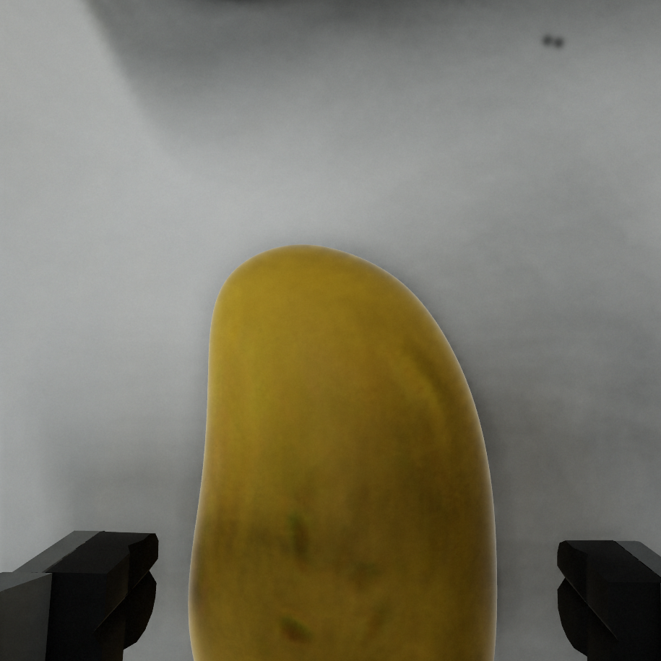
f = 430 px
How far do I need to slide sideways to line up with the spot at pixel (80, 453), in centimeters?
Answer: Just about 7.7 centimeters left.
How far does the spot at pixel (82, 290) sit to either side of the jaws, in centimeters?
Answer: Should be 7.5 centimeters left.
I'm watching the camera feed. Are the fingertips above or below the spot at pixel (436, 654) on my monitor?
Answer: The fingertips appear above the spot at pixel (436, 654) in the photo.
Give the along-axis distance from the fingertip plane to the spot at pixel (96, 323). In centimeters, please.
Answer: Around 2.9 centimeters to go.
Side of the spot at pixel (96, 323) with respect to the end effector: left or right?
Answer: It's left for the spot at pixel (96, 323).
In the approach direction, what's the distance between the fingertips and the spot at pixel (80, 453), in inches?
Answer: The spot at pixel (80, 453): 1.3 inches.
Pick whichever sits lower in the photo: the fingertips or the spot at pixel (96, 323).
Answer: In the photo, the fingertips appear lower than the spot at pixel (96, 323).
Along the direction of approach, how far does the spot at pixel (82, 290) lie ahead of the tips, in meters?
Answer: 0.028 meters or so.
